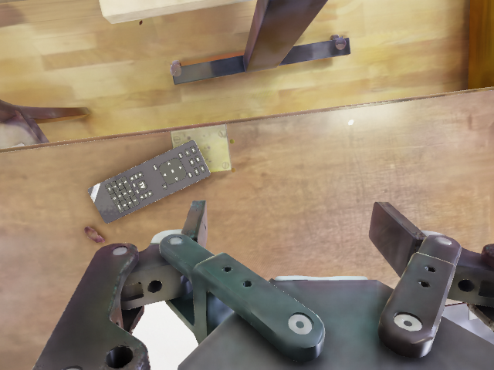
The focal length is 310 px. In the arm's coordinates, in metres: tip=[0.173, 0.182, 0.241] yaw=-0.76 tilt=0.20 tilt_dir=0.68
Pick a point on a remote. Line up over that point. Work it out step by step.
Remote: pixel (133, 183)
Going straight down, the gripper lands at: (249, 161)
Offset right in the picture ≈ -0.159 m
Offset up in the picture ≈ -0.030 m
Picture right, in the arm's axes = (cos(yaw), sin(yaw)) = (cos(-0.76), sin(-0.76)) = (0.725, -0.689)
Picture up, in the arm's axes = (-sin(yaw), cos(yaw)) = (0.689, 0.725)
Move = offset right · picture right + offset up · picture up = -0.159 · (0.725, -0.689) + (-0.030) · (0.689, 0.725) = (-0.136, 0.088) m
New position = tip + move = (0.173, 0.182) + (-0.136, 0.088) = (0.037, 0.270) m
Length of the move = √((-0.136)² + 0.088²) = 0.162 m
Lined up to begin with (within 0.02 m)? 0.162 ≥ 0.02, so no
